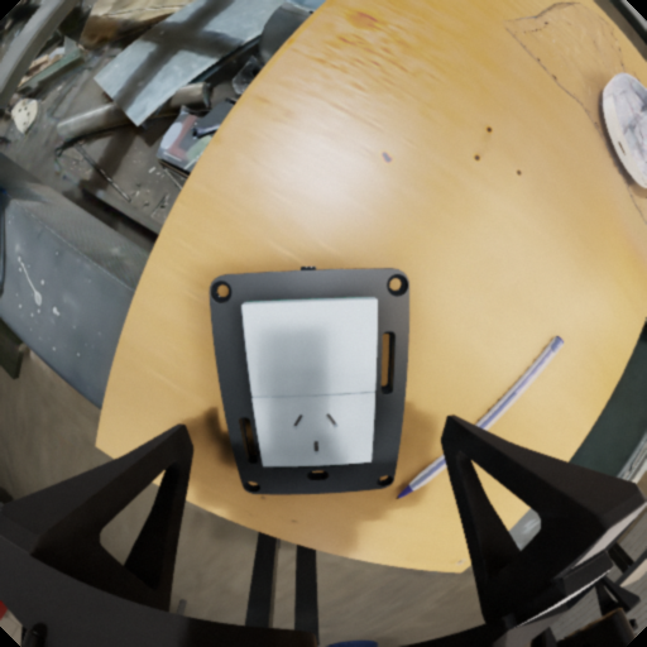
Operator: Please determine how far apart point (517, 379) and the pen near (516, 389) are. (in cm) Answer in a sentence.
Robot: In the real scene, point (517, 379) and the pen near (516, 389) are separated by 0.8 cm, point to point.
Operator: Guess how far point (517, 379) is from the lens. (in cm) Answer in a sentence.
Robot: The camera is separated from point (517, 379) by 16.0 cm.
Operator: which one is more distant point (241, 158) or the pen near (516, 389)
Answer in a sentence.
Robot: In terms of distance to the camera, between point (241, 158) and the pen near (516, 389) the larger belongs to the pen near (516, 389).
